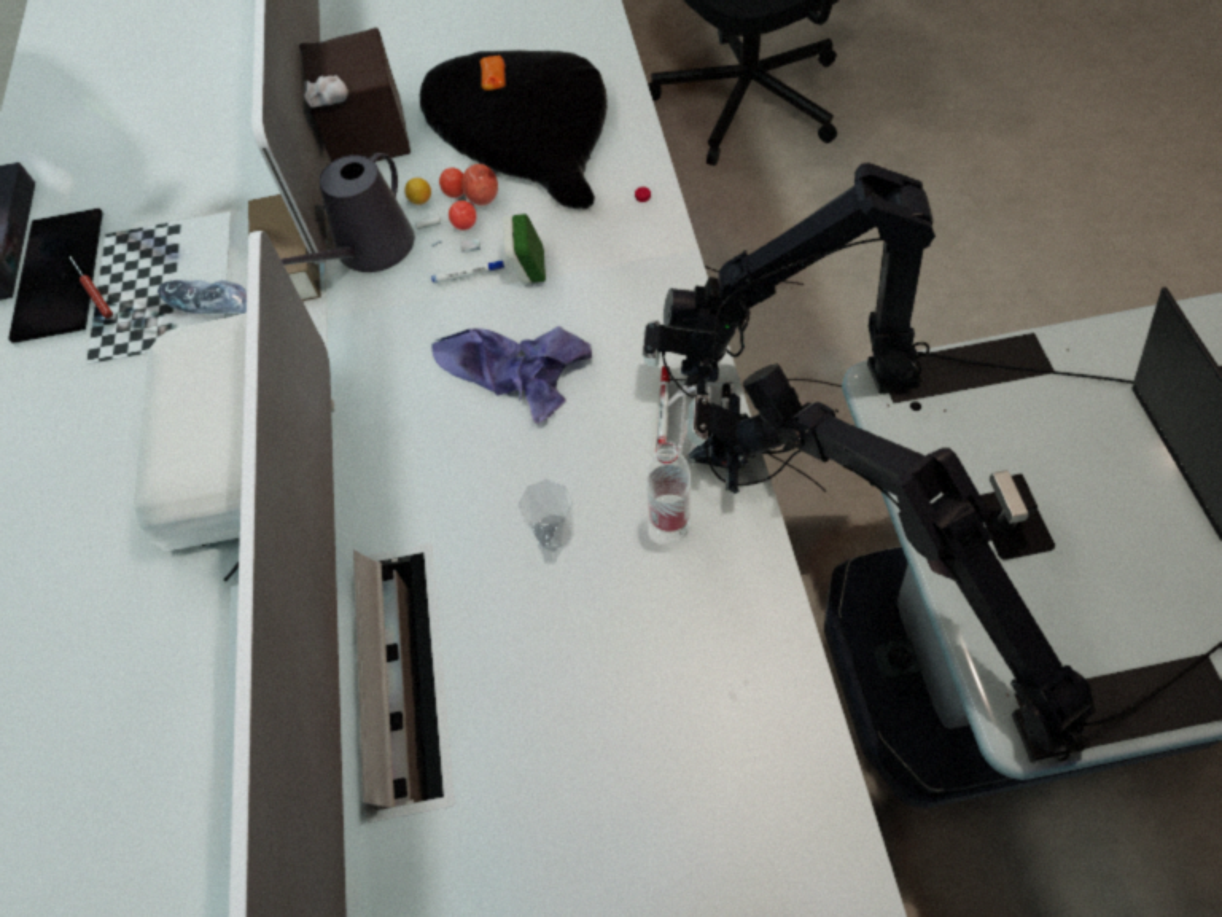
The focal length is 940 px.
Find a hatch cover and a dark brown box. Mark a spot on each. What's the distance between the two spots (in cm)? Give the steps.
Hatch cover: at (377, 734), depth ≈ 130.3 cm
Dark brown box: at (360, 67), depth ≈ 181.7 cm
Gap in the image plane ≈ 115.5 cm
Depth gap = 181.7 − 130.3 = 51.4 cm
Straight-line distance = √(gap in the image plane² + depth gap²) = √(115.5² + 51.4²) = 126.4 cm
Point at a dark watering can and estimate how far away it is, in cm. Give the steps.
Location: (358, 206)
Edge pixels: (346, 267), (356, 156)
Apparent size = √((356 − 346)² + (267 − 156)²) = 111 px
Physical size ≈ 20.5 cm
Depth = focal length × physical size ÷ apparent size = 940 × 20.5 ÷ 111 = 173.6 cm
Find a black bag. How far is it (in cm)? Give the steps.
Location: (565, 126)
Edge pixels: (420, 109), (601, 134)
Apparent size = √((601 − 420)² + (134 − 109)²) = 183 px
Physical size ≈ 38.7 cm
Depth = focal length × physical size ÷ apparent size = 940 × 38.7 ÷ 183 = 198.8 cm
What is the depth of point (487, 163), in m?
1.864
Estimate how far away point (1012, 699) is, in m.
1.273
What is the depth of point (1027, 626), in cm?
113.8
